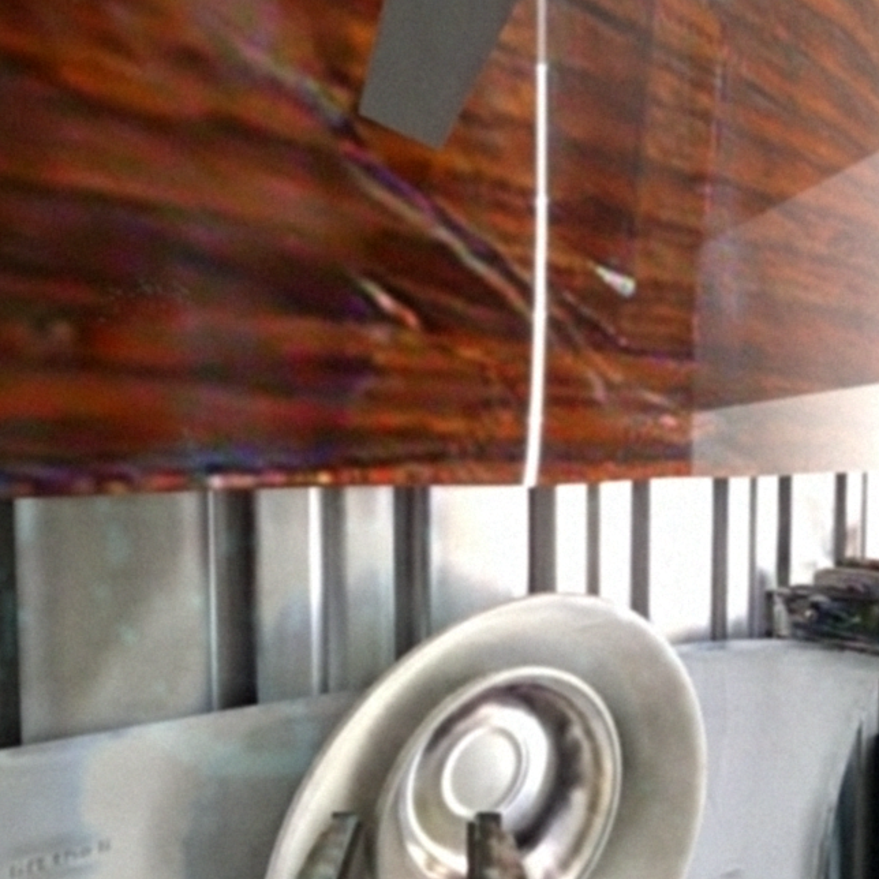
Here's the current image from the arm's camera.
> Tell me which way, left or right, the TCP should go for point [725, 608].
Going by the photo, right.
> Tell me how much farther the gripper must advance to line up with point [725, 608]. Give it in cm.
7.9 cm forward.
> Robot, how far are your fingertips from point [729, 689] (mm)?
I'd put it at 129 mm.
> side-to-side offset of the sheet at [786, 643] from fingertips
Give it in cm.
For the sheet at [786, 643]: 13.4 cm right.
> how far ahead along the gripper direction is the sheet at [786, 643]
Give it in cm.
About 8.3 cm.
